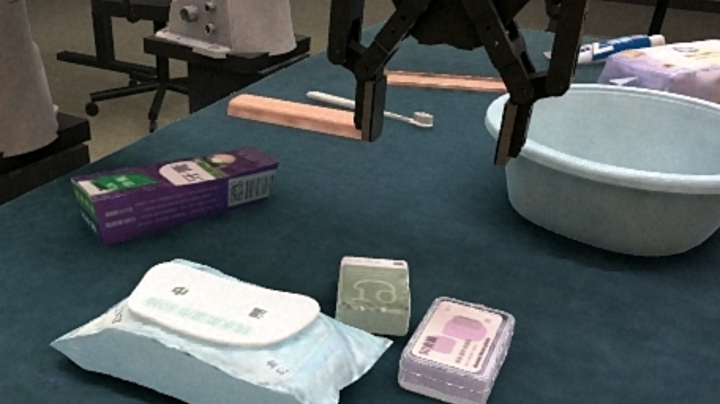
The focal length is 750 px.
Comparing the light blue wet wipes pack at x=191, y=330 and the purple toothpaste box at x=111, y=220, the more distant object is the purple toothpaste box.
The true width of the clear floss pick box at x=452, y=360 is 0.06 m.
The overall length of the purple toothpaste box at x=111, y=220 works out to 0.18 m.
